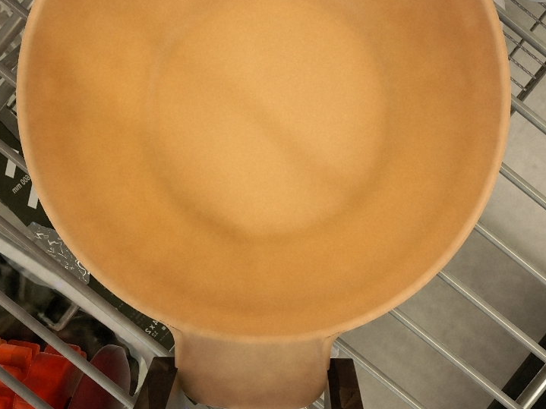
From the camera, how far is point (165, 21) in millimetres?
190

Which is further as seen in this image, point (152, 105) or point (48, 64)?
point (152, 105)

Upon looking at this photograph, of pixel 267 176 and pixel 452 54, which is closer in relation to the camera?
pixel 452 54

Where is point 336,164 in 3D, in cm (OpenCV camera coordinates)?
(2.1, -1.3, 19.6)

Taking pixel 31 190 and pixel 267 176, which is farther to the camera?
pixel 31 190

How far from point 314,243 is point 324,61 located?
0.06 m

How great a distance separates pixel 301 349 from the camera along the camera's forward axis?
152 mm

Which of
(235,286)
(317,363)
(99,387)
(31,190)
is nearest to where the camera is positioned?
(317,363)

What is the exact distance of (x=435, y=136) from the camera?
18.0 cm

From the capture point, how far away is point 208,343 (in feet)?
0.50

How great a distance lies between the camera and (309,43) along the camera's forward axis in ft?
0.63

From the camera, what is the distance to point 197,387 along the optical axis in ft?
0.51

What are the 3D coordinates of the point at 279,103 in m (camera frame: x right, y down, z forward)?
(0.002, -0.032, 0.195)

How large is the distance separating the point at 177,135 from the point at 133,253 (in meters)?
0.04

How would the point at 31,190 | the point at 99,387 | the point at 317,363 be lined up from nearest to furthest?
the point at 317,363, the point at 99,387, the point at 31,190

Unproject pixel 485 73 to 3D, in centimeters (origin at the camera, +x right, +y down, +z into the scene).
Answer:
(5.4, -3.3, 15.3)

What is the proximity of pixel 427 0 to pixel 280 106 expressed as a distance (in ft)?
0.18

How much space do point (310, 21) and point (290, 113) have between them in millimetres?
29

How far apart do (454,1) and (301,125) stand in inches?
2.36

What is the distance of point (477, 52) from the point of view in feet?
0.51

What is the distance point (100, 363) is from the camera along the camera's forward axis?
0.60 m

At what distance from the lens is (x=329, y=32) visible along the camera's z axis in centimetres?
19.3

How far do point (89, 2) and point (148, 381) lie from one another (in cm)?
10.2
